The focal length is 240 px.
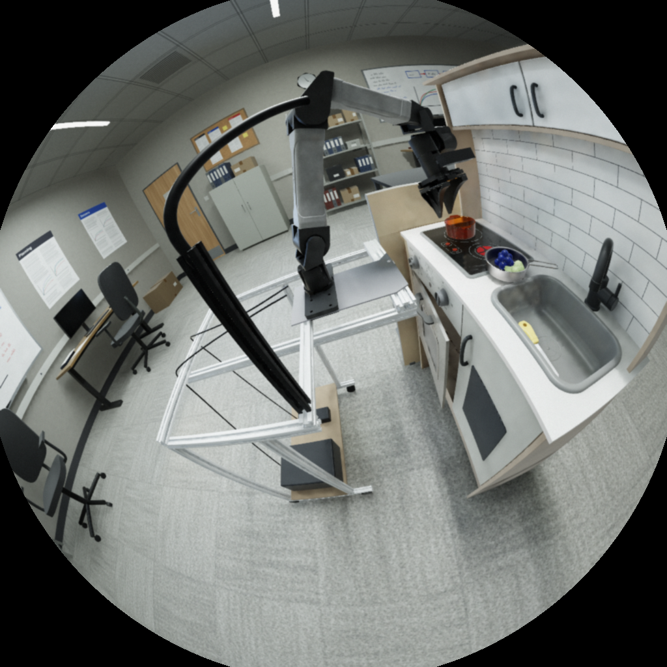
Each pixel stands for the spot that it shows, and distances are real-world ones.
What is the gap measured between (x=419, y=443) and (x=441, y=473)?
0.525ft

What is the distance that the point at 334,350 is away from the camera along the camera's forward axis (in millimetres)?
1382

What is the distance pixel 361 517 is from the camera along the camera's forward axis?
2.314ft

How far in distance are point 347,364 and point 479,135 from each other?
1.16m

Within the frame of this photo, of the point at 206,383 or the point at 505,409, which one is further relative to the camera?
the point at 206,383

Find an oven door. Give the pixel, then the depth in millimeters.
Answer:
[438, 366], 633 millimeters

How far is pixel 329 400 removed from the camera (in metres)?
1.04

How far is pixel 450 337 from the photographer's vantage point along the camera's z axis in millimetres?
663

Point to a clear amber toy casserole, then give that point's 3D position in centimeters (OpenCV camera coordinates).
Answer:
(453, 224), at (33.5, -30.4, 56.6)

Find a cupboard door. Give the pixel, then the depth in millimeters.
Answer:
[475, 105], 287 millimeters

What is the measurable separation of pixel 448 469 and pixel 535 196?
2.960 feet

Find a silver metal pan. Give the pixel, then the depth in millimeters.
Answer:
(510, 276), 358 millimeters

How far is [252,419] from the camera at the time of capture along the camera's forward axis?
3.949 ft

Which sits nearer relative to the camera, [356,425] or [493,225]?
[493,225]

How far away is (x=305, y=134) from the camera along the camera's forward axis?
316 millimetres

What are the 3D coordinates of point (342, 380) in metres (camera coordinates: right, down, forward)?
(0.045, 0.240, 1.207)

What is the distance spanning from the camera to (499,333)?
310 mm

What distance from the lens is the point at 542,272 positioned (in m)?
0.36

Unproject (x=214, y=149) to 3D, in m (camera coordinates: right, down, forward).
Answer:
(-0.103, -0.159, 0.147)

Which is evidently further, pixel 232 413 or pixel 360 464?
pixel 232 413

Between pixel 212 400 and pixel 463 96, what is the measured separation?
1.84m
